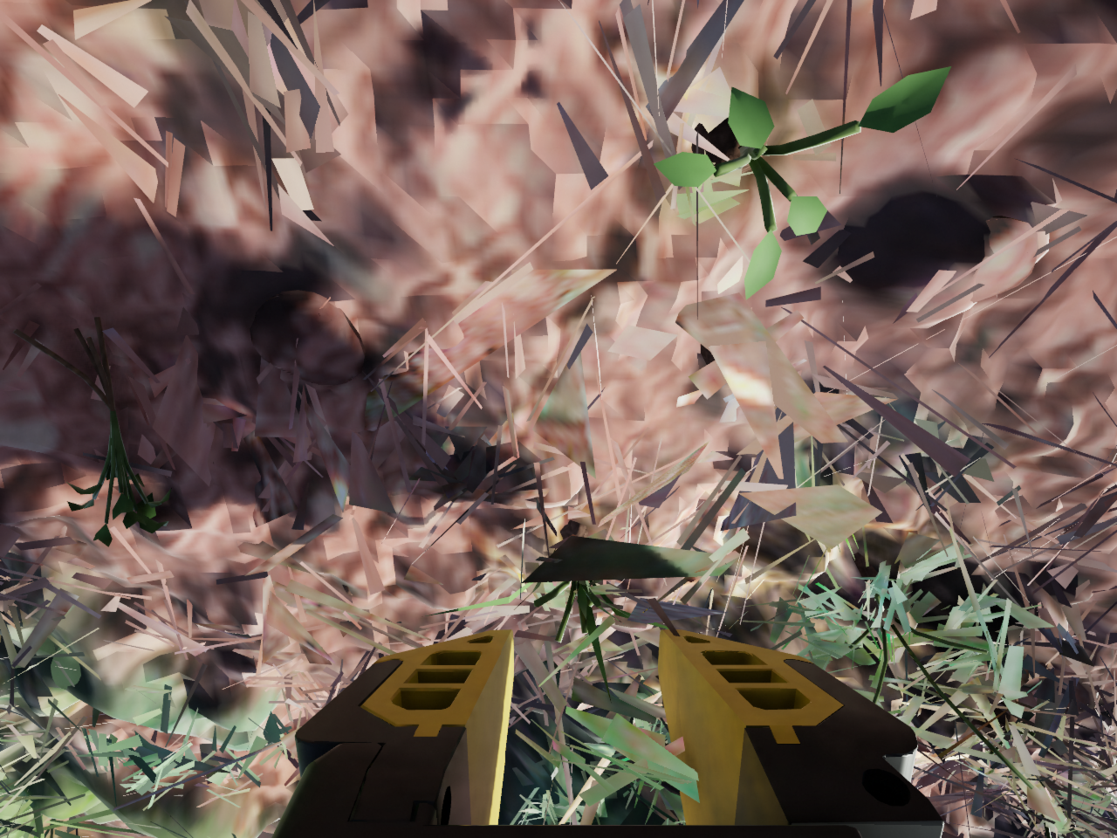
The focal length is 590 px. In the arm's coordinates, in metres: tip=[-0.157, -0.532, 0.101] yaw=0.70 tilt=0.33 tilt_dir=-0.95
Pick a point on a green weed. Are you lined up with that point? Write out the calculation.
Green weed: at (126, 504)
Going straight down, the gripper lands at: (585, 598)
Gap right in the picture ≈ -0.118 m
Gap up in the picture ≈ 0.032 m
Picture right, in the arm's axes = (cos(yaw), sin(yaw)) = (cos(0.70), sin(0.70)) = (0.765, 0.644)
Picture up, in the arm's axes = (-sin(yaw), cos(yaw)) = (-0.644, 0.765)
Move = gap right × picture right + gap up × picture up = -0.118 × (0.765, 0.644) + 0.032 × (-0.644, 0.765) = (-0.111, -0.052) m
Target = tip + move = (-0.157, -0.532) + (-0.111, -0.052) = (-0.268, -0.584) m
Distance to move = √((-0.111)² + (-0.052)²) = 0.123 m
Lined up (within 0.02 m)? 0.123 ≥ 0.02, so no
